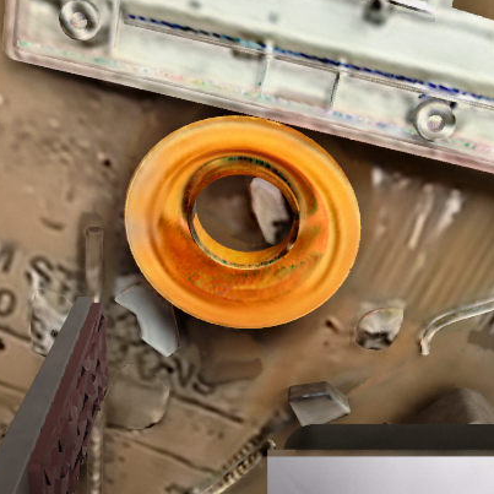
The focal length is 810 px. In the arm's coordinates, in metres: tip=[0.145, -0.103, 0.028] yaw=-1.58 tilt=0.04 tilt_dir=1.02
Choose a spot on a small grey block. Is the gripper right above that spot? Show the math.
Small grey block: at (305, 397)
Where the gripper would land: (316, 226)
Error right in the image: about -0.002 m
Error up in the image: about -0.059 m
Image right, in the arm's axes = (cos(yaw), sin(yaw)) = (cos(-1.58), sin(-1.58)) = (-0.009, -1.000)
Image up, in the arm's axes = (-sin(yaw), cos(yaw)) = (1.000, -0.009)
Move = error right * image right + error up * image up = -0.002 * (-0.009, -1.000) + (-0.059) * (1.000, -0.009) = (-0.059, 0.003) m
Target = tip + move = (0.145, -0.103) + (-0.059, 0.003) = (0.086, -0.100) m
Distance to move = sqrt((-0.059)^2 + 0.003^2) = 0.059 m
Lined up (within 0.02 m)? 0.059 >= 0.02, so no
